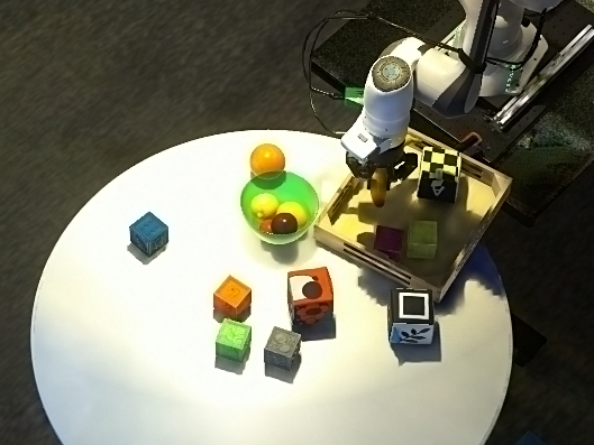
The blue cube at <148, 231> is at a depth of 3.57 metres.
The magenta cube at <389, 239> is at a depth of 3.58 metres.
The green cube at <227, 340> is at a depth of 3.45 metres.
The spot at <121, 61> is at a depth of 5.17 metres.
The spot at <433, 213> is at a depth of 3.67 metres.
The spot at <310, 122> is at a depth of 5.08 metres.
